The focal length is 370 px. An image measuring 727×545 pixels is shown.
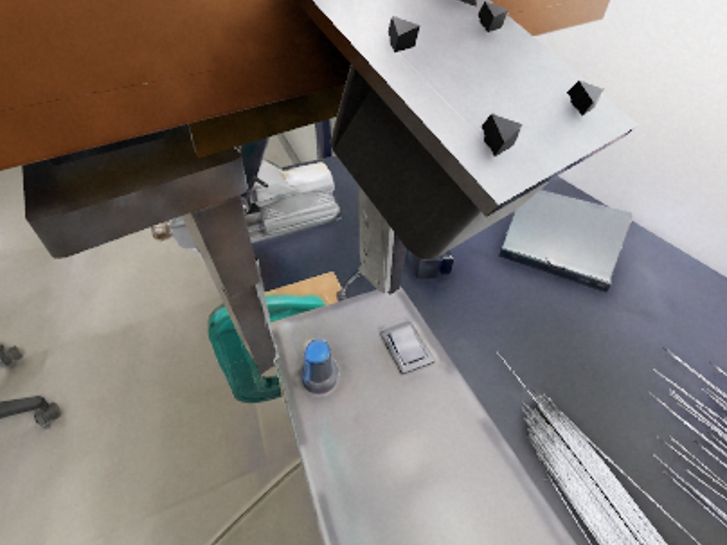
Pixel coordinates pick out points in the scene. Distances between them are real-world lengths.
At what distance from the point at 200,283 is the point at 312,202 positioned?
1.210 meters

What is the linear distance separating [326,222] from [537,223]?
21.4 cm

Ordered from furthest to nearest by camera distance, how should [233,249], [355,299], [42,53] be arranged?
[355,299] → [233,249] → [42,53]

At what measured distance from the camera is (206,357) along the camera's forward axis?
1.219 m

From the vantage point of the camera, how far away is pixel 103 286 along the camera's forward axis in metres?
1.413

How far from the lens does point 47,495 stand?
0.958 meters

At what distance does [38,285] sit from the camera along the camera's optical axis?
1414 mm

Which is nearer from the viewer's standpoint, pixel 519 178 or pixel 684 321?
pixel 519 178

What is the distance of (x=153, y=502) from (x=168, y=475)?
0.057m

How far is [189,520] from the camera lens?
93.5 centimetres

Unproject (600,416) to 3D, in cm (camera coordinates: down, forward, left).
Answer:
(8.9, 27.0, -15.5)

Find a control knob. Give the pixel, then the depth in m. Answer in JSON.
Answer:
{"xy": [324, 367], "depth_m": 0.143}

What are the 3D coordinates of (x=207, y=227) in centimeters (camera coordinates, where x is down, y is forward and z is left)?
(-0.9, 6.3, 2.8)

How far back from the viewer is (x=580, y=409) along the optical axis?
0.896 feet

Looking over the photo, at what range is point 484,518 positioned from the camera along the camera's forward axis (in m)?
0.126

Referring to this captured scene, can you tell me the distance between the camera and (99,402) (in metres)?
1.113

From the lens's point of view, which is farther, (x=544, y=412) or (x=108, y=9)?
(x=544, y=412)

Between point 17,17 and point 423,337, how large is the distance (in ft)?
0.521
